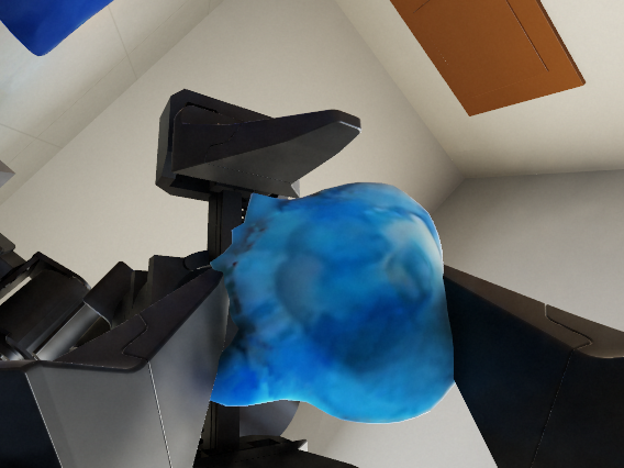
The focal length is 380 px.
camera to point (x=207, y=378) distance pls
Approx. 0.084m
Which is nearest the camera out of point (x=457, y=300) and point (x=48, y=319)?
Point (x=457, y=300)
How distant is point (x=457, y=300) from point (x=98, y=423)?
Approx. 0.075m
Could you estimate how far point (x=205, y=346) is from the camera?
Approx. 0.083m
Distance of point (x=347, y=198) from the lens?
Approx. 0.101m
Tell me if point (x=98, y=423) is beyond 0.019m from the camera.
Yes
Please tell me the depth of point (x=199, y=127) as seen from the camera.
Approx. 0.137m
